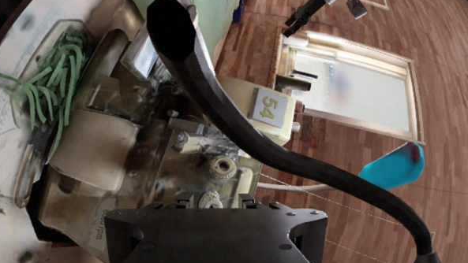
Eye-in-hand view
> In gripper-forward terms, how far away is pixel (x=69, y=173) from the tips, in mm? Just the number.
42
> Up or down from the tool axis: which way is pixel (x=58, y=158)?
up
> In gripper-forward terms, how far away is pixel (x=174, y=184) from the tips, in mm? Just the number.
58
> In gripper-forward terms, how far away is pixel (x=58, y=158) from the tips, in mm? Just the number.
44
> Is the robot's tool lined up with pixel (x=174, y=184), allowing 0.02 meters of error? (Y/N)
N
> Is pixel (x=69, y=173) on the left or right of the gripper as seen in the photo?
left
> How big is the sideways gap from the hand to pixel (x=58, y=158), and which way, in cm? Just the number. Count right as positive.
-16.1
